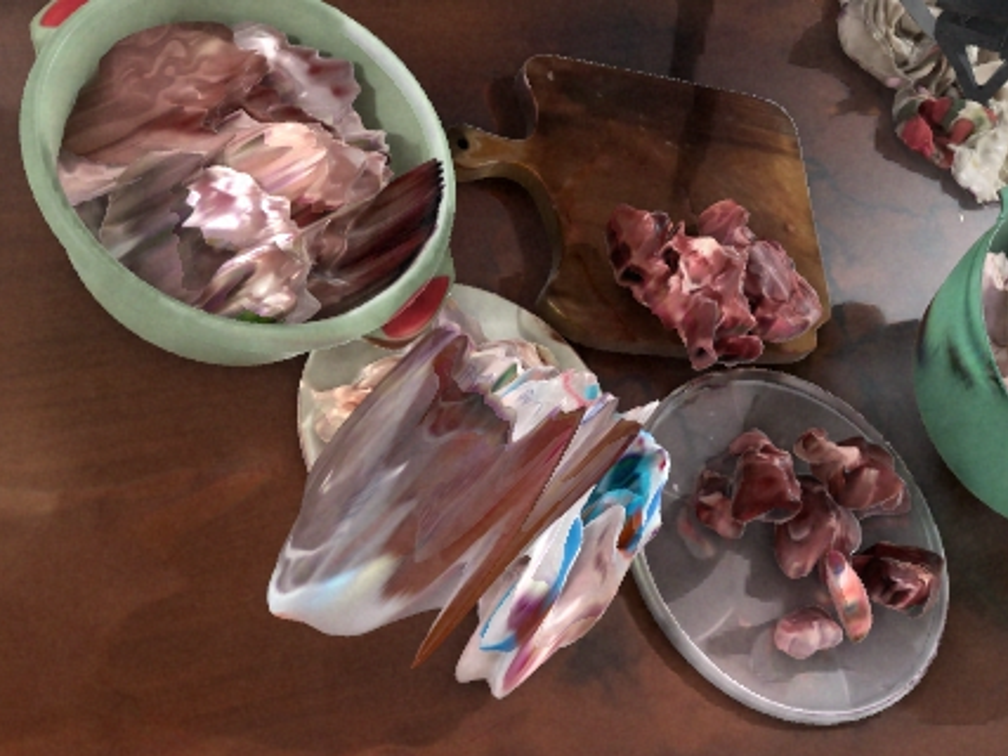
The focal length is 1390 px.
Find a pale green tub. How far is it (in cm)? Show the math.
Pixel: (388, 322)
Edge pixels: (28, 183), (455, 183)
Size in pixels = 455 - 28 = 427 px
True size ≈ 27.9 cm
Distance = focal length · true size / size in pixels = 1390 · 27.9 / 427 = 90.8 cm
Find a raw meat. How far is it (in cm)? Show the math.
Pixel: (317, 157)
Edge pixels: (215, 129), (363, 202)
Size in pixels = √((363 - 215)² + (202 - 129)²) = 165 px
True size ≈ 10.9 cm
Distance = focal length · true size / size in pixels = 1390 · 10.9 / 165 = 91.8 cm
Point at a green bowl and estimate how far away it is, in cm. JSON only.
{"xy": [992, 454], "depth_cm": 104.2}
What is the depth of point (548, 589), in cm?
85.7
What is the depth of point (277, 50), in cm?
95.9
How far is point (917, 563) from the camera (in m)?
1.023
